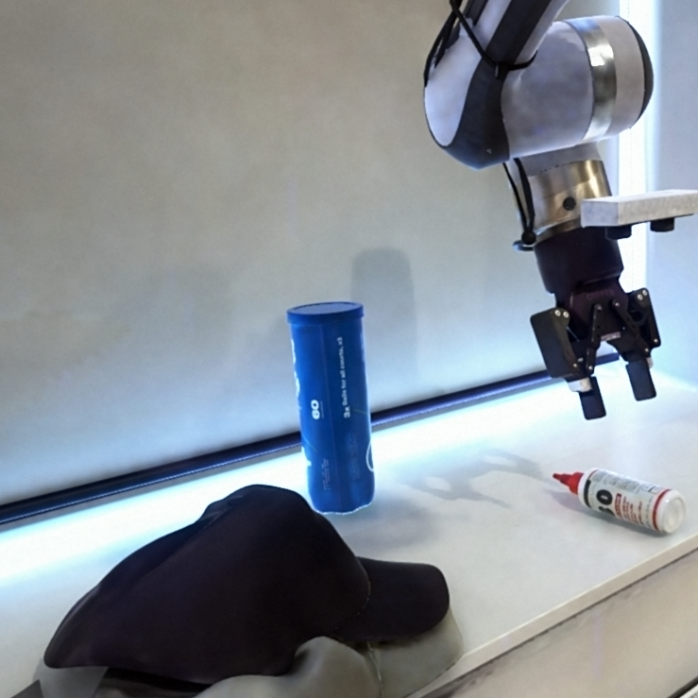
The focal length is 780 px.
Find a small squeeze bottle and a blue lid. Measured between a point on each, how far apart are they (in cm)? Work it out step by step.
Small squeeze bottle: at (634, 502), depth ≈ 73.6 cm
Blue lid: at (346, 309), depth ≈ 78.2 cm
Offset across the image ≈ 33.4 cm
Depth offset = 78.2 - 73.6 = 4.6 cm
Distance = sqrt(offset across the image^2 + depth offset^2) = sqrt(33.4^2 + 4.6^2) = 33.7 cm
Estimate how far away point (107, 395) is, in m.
0.791
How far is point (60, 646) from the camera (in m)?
0.505
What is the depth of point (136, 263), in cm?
78.9
